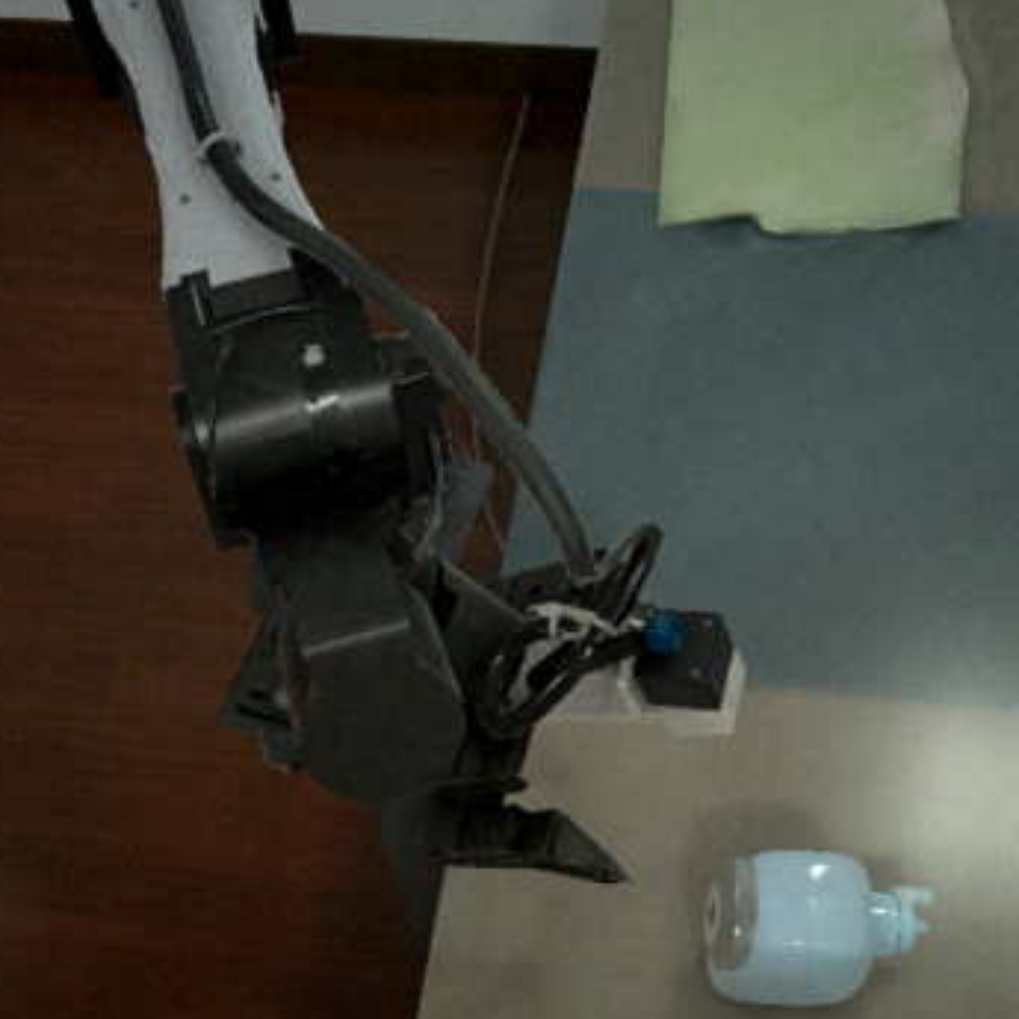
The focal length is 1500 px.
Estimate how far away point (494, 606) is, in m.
0.597
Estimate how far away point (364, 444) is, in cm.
51.6
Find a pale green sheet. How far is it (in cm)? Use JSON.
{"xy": [831, 149], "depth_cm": 111.5}
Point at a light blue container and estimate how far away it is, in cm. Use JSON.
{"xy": [757, 937], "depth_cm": 70.7}
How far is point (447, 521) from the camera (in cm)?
95.6
